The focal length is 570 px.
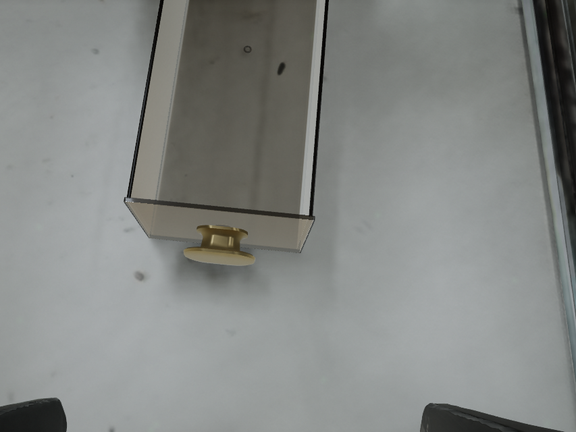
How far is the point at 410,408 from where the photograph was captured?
0.27m

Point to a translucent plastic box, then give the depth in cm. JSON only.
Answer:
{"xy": [222, 148], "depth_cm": 29.6}

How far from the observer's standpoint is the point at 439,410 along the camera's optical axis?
128 millimetres

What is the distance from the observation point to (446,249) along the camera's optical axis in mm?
292

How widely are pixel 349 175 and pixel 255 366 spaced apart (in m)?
0.11

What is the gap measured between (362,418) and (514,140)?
0.548 ft

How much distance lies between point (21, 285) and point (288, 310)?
0.424 ft

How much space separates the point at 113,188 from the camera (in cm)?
28.8

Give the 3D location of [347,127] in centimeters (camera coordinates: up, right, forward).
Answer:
(4.8, 3.2, 30.7)

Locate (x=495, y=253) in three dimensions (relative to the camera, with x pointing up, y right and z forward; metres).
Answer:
(-0.019, 0.106, 0.293)

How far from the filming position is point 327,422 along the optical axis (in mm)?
265

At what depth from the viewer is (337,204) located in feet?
0.97

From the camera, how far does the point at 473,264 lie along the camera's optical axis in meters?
0.29

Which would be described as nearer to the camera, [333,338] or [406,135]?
[333,338]

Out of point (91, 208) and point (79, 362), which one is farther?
point (91, 208)

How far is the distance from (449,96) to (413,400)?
0.16m

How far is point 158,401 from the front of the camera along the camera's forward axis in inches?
10.32

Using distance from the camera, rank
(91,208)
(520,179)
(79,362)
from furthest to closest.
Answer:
(520,179) → (91,208) → (79,362)
